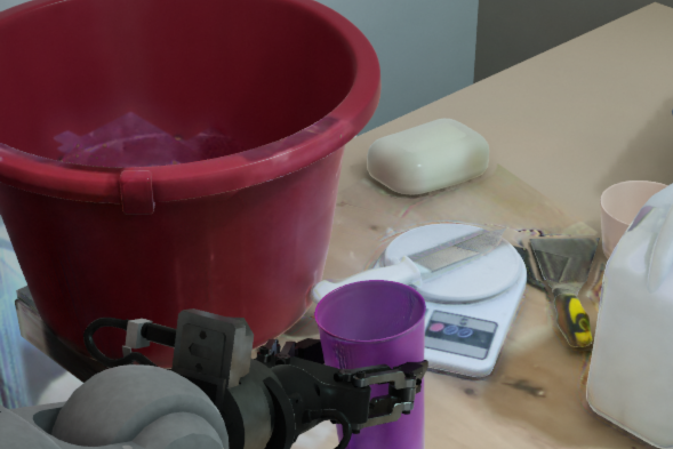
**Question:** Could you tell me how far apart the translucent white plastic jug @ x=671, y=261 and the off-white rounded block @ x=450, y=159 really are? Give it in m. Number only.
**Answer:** 0.5

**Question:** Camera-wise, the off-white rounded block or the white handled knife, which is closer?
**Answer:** white handled knife

